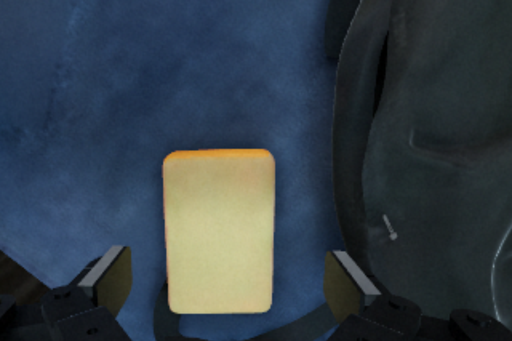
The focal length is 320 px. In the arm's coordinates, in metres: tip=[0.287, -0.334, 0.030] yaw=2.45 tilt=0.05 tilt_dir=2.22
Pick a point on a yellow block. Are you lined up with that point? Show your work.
Yellow block: at (242, 192)
Spot straight below the gripper: (223, 222)
Gap right in the picture: about 0.012 m
Gap up in the picture: about 0.019 m
Picture right, in the arm's axes = (cos(yaw), sin(yaw)) = (cos(2.45), sin(2.45)) = (-0.770, 0.638)
Picture up, in the arm's axes = (-sin(yaw), cos(yaw)) = (-0.638, -0.770)
Move = gap right * picture right + gap up * picture up = 0.012 * (-0.770, 0.638) + 0.019 * (-0.638, -0.770) = (-0.021, -0.007) m
Target = tip + move = (0.287, -0.334) + (-0.021, -0.007) = (0.266, -0.341) m
Length of the move = sqrt((-0.021)^2 + (-0.007)^2) = 0.022 m
Lined up (within 0.02 m)? 0.022 >= 0.02, so no
